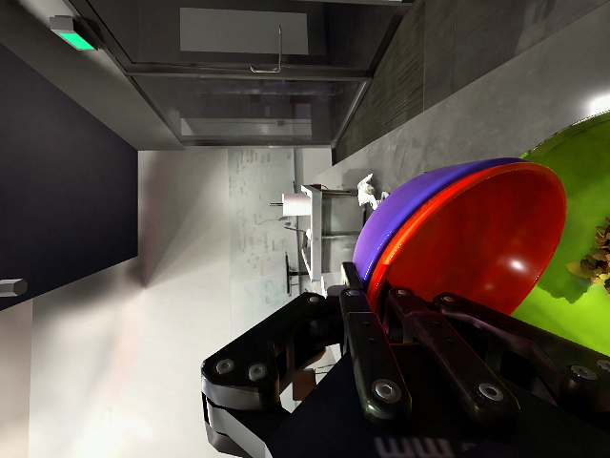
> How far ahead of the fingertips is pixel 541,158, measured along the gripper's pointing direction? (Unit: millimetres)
Approx. 51 millimetres.
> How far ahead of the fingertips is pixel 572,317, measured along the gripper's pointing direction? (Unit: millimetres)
Approx. 38 millimetres.
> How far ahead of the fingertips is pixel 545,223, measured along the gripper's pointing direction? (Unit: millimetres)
Approx. 9 millimetres.
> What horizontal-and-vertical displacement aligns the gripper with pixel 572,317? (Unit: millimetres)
That's 185 millimetres to the right and 54 millimetres down.
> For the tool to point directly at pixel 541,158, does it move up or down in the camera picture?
Go up.
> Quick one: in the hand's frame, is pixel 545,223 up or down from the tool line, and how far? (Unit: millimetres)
The up/down offset of pixel 545,223 from the tool axis, in the gripper's frame, is 32 millimetres up.
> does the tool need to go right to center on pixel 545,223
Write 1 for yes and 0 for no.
1
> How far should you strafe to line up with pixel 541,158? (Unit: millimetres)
About 142 millimetres to the right, I think.
